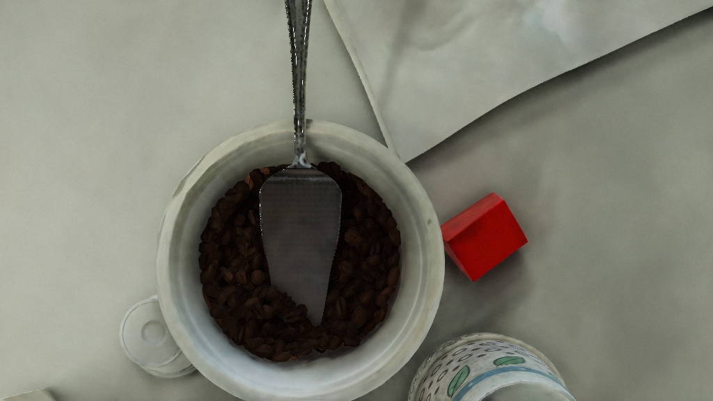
Does the steel cake server @ column 308, row 198 fall at a range of less than 0.6 m from the camera? (Y/N)
Y

Does point column 116, row 103 fall at a range of less than 0.2 m from the camera? (Y/N)
N

Does point column 315, row 106 fall at a range of less than 0.7 m from the camera? (Y/N)
Y

Does point column 190, row 101 fall at a range of less than 0.4 m from the camera? (Y/N)
N

Does point column 33, row 129 fall at a range of less than 0.9 m from the camera? (Y/N)
Y

Does point column 660, row 305 fall at a range of less than 1 m from the camera? (Y/N)
Y

please estimate depth for point column 515, row 294
Measure in meters. Tell me briefly.
It's roughly 0.520 m from the lens.

Please tell me the depth of point column 63, row 259 as seen from the camera. Measure in meters. Tell me briefly.
0.527 m from the camera.

